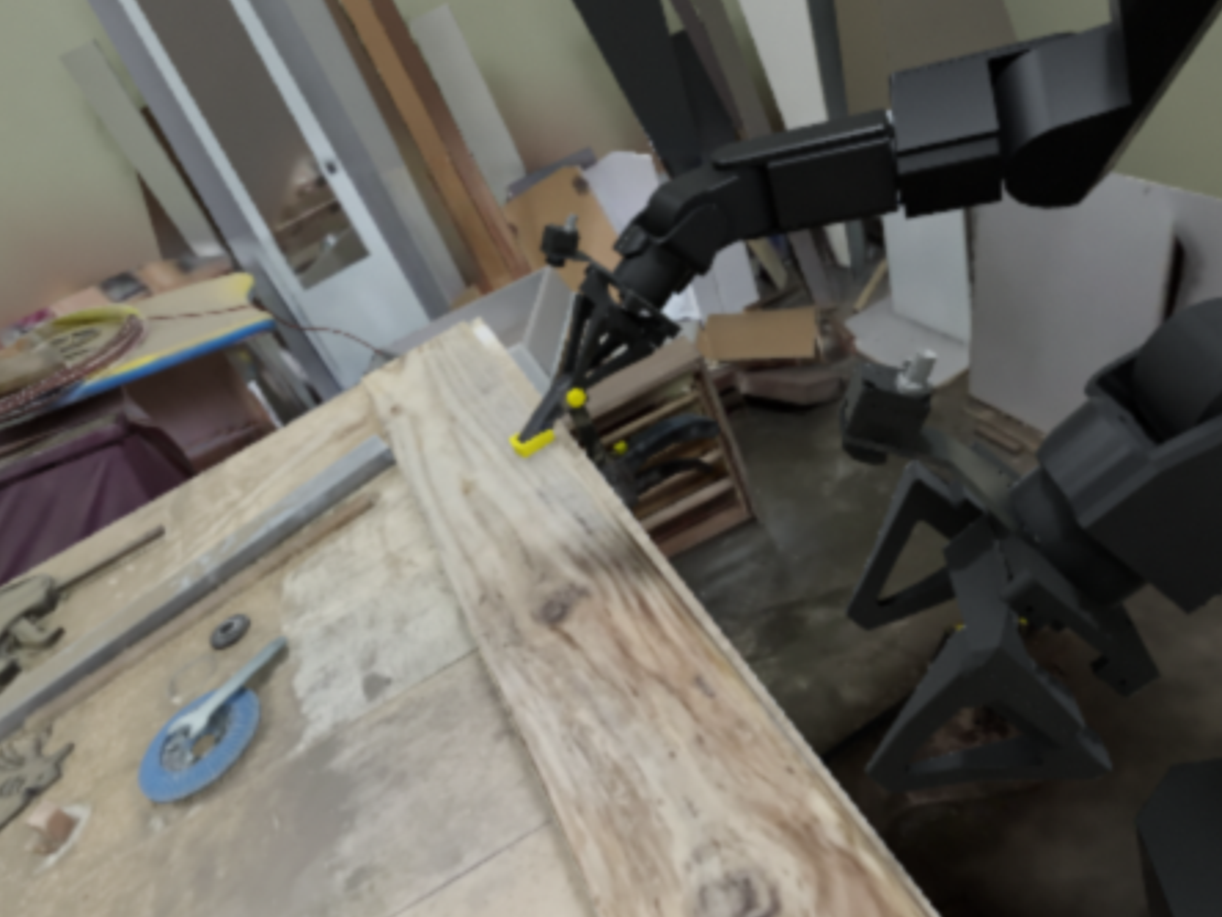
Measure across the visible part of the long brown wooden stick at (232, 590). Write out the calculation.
Physical span ≈ 38.0 cm
Edge pixels: (24, 729), (371, 498)
Span in pixels = √((371 - 24)² + (729 - 498)²) = 417 px
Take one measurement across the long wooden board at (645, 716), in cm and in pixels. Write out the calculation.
Physical span ≈ 14.4 cm
Edge pixels: (545, 796), (726, 654)
Span in pixels = √((726 - 545)² + (796 - 654)²) = 230 px
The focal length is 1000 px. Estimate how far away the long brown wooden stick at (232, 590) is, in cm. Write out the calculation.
Distance = focal length · physical span / span in pixels = 1000 · 38.0 / 417 = 91.1 cm
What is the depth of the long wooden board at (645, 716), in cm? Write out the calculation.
Distance = focal length · physical span / span in pixels = 1000 · 14.4 / 230 = 62.6 cm
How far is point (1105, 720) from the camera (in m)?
1.521
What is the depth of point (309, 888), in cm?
66.3
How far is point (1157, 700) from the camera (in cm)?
151.2
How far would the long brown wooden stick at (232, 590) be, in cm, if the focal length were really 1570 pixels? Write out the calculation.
Distance = focal length · physical span / span in pixels = 1570 · 38.0 / 417 = 143.1 cm
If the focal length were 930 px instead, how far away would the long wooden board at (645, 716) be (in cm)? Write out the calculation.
Distance = focal length · physical span / span in pixels = 930 · 14.4 / 230 = 58.2 cm
